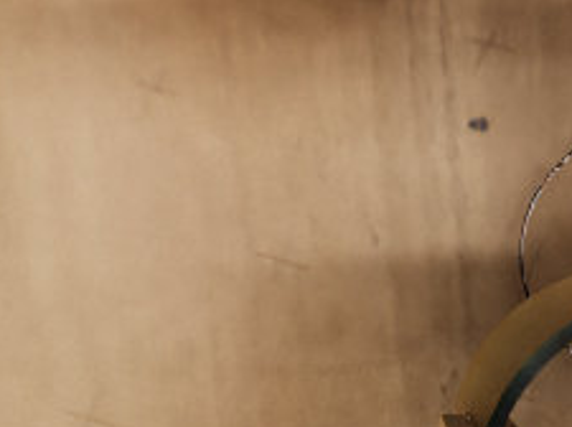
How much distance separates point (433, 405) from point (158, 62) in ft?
0.460

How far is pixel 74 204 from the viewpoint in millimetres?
254

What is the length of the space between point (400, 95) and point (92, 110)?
0.096 meters

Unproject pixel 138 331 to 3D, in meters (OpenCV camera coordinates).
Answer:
(-0.049, 0.039, 0.258)

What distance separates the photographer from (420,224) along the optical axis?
9.69 inches

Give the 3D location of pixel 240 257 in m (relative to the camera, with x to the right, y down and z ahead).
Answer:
(-0.015, 0.014, 0.252)

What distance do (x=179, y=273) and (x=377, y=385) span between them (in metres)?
0.074

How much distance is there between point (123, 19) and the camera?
0.804 ft

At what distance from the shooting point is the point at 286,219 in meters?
0.249

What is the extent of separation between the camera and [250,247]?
0.825ft

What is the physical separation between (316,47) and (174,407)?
126 mm

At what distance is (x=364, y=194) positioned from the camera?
9.70 inches

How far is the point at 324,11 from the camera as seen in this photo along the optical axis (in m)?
0.240

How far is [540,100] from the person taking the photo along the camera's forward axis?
0.239 metres

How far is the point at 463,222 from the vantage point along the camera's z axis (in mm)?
245

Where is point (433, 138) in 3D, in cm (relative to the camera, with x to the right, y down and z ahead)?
(4.5, -2.3, 24.2)
